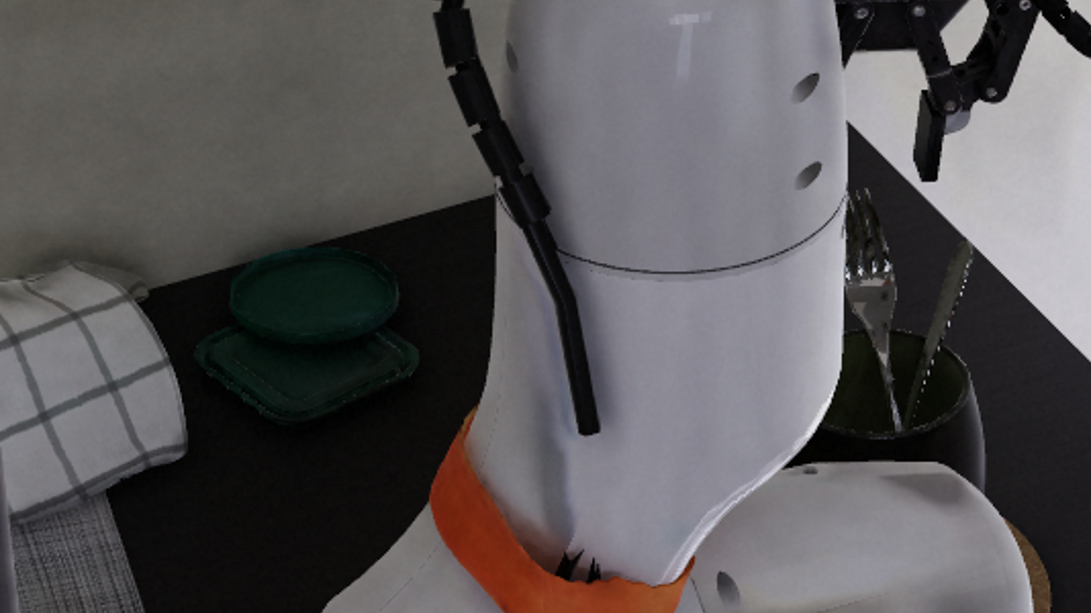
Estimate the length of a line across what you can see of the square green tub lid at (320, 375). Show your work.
True size ≈ 9.8 cm
Opposite edges: (210, 374), (408, 376)
Size in the image = √((408 - 210)² + (376 - 374)²) = 198 px
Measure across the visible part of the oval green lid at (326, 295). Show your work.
True size ≈ 8.6 cm
Opposite edges: (228, 295), (398, 295)
Size in the image = 398 - 228 = 170 px
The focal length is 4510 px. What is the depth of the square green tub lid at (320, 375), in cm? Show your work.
Depth = focal length · true size / size in the image = 4510 · 9.8 / 198 = 223.2 cm
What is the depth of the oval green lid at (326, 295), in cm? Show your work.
Depth = focal length · true size / size in the image = 4510 · 8.6 / 170 = 228.2 cm
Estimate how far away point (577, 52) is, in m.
1.342
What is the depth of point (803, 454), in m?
2.056
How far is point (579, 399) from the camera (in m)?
1.391
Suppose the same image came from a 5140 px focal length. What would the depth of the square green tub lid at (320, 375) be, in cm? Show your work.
Depth = focal length · true size / size in the image = 5140 · 9.8 / 198 = 254.4 cm
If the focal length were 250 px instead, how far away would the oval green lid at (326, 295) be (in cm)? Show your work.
Depth = focal length · true size / size in the image = 250 · 8.6 / 170 = 12.6 cm
